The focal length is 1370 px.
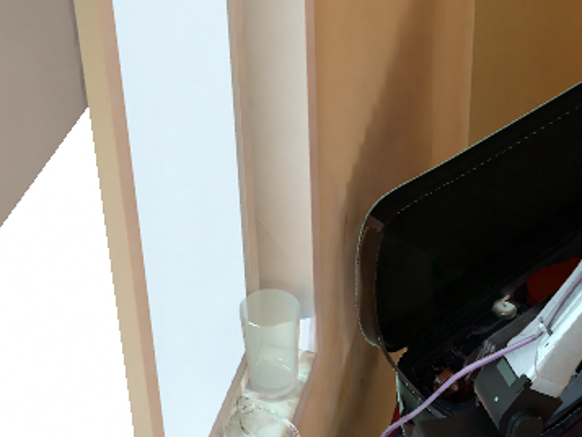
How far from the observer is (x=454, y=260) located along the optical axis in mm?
1993

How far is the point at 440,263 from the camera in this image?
77.65 inches

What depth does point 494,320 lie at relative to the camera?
78.31 inches

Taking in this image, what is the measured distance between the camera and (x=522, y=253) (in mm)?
2081

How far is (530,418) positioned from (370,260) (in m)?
0.427

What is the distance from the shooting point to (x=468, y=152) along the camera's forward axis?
1879 mm

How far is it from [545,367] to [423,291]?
56.6 cm

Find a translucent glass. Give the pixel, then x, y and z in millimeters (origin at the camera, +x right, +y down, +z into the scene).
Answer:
(271, 335), at (-22, 131, 1540)

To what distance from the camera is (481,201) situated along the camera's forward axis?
198.0 cm

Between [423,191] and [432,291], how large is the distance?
236 millimetres

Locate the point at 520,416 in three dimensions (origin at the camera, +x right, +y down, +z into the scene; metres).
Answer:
(0.237, 0.205, 1.420)

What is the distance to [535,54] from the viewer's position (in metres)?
3.024

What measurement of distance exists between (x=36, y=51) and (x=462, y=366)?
1067 mm

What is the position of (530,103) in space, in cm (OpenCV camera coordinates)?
(53.9, -25.9, 309.7)

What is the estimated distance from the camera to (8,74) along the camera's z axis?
0.940 metres

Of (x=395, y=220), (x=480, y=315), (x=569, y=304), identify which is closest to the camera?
(x=569, y=304)

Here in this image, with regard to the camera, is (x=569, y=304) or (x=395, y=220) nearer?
(x=569, y=304)
